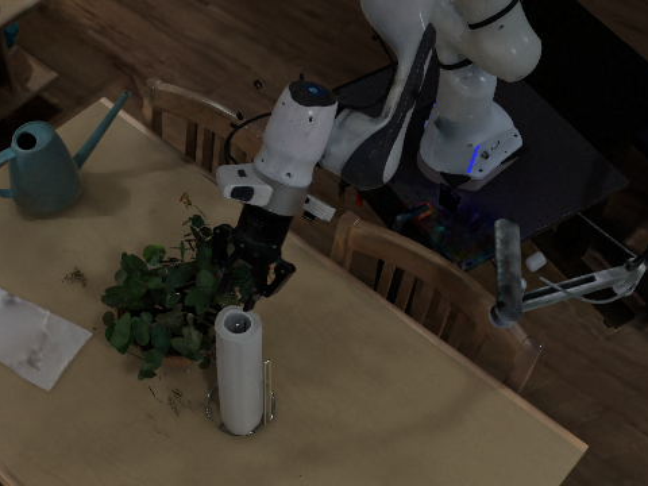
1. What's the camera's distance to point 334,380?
Looking through the camera, point 334,380 is about 1.90 metres away.
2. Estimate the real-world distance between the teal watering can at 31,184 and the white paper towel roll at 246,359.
The Euclidean distance from the teal watering can at 31,184 to the white paper towel roll at 246,359 measures 0.68 metres.
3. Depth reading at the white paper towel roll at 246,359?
From the viewpoint of this photo, the white paper towel roll at 246,359 is 1.65 metres away.
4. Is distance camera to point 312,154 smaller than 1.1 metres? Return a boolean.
False
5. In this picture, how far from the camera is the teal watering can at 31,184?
The estimated depth of the teal watering can at 31,184 from the camera is 2.03 metres.
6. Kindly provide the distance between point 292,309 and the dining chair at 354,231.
Taking depth into account, point 292,309 and the dining chair at 354,231 are 0.20 metres apart.
